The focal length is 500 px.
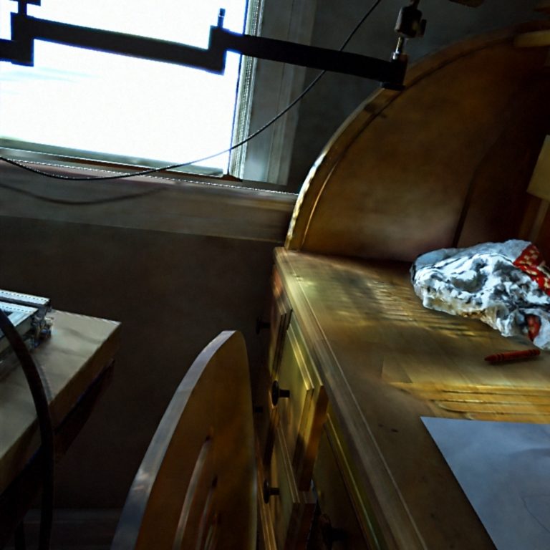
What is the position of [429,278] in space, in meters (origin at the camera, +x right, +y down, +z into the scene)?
(0.203, 0.004, 0.652)

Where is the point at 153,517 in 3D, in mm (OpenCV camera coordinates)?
(-61, 121, 247)

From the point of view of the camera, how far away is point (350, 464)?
429mm

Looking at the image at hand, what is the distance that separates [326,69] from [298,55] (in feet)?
0.130

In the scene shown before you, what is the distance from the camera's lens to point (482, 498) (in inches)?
13.60

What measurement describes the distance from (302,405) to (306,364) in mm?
47

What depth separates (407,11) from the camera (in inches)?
23.18

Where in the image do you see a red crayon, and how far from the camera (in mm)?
[523,354], 566 mm

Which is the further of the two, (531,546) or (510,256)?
(510,256)

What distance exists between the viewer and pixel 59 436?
40.8cm

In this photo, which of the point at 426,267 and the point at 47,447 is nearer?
the point at 47,447

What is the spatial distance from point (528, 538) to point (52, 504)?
33.3 centimetres

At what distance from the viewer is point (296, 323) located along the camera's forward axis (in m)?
0.654

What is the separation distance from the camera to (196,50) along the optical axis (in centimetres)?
61.8

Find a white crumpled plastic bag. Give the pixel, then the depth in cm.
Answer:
(500, 270), 65.0 cm

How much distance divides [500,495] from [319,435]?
0.228 m

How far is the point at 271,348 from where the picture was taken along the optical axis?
764 millimetres

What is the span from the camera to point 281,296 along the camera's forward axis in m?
0.752

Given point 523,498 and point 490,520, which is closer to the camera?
point 490,520

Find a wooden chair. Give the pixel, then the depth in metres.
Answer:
[199, 487], 0.328 metres
